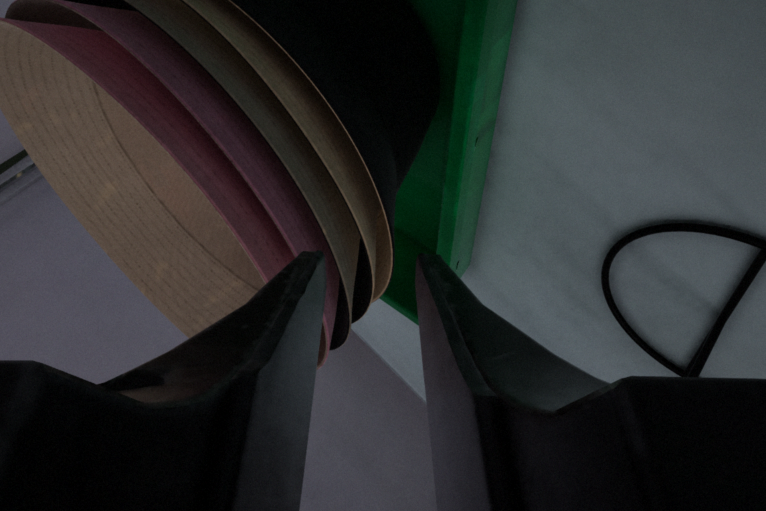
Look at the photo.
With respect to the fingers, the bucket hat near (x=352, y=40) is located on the left.
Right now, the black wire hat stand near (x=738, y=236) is 10.3 inches from the gripper tips.
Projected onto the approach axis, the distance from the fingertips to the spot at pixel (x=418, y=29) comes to 8.9 inches.
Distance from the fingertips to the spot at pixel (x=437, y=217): 13.9 inches.
